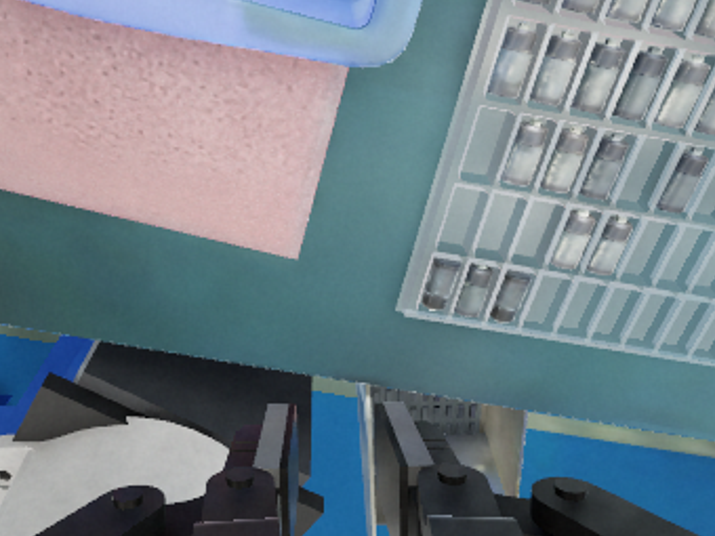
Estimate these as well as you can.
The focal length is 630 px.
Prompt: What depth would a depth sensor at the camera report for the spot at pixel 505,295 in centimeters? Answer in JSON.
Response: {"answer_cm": 29.1}

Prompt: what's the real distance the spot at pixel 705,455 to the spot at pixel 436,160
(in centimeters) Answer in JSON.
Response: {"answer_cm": 141.5}

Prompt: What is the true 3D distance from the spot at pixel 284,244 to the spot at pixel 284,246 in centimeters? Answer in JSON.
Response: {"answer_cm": 0.1}

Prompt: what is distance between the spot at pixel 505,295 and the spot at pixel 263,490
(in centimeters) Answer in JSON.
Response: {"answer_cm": 20.3}

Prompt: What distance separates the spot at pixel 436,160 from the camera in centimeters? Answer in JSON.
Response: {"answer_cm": 27.1}

